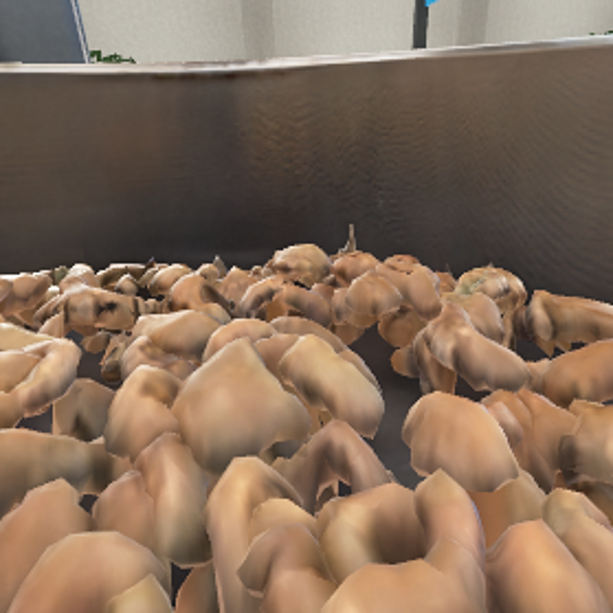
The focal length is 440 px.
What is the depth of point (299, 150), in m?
0.274
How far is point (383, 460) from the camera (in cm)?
16.3
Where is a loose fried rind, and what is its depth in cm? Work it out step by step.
Position in the image: (249, 416)
Opposite edges: (191, 452), (278, 381)
Apparent size = sqrt((278 - 191)**2 + (452 - 381)**2) = 112 px
Real size ~ 3.0 cm
Distance from the camera = focal length * real size / apparent size = 440 * 3.0 / 112 = 11.8 cm
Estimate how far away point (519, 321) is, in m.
0.213
